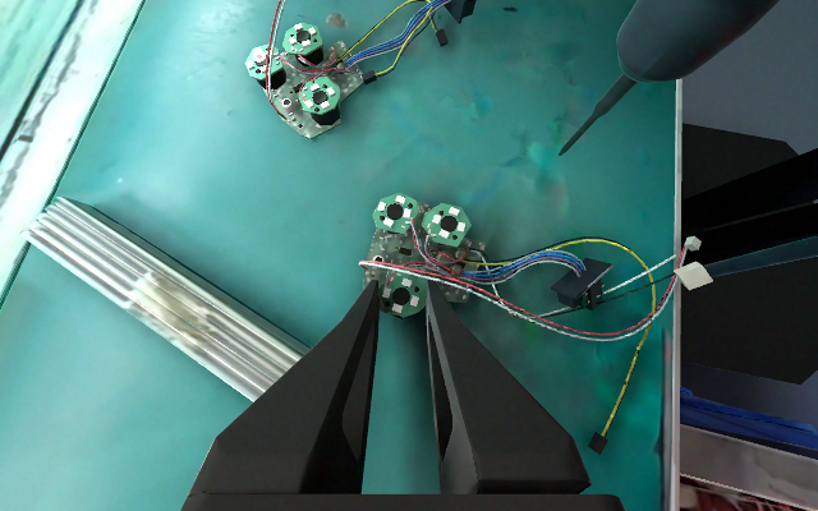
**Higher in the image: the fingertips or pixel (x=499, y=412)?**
The fingertips.

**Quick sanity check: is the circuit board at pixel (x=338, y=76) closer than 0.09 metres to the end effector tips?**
No.

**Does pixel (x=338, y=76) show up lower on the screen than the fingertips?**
No.

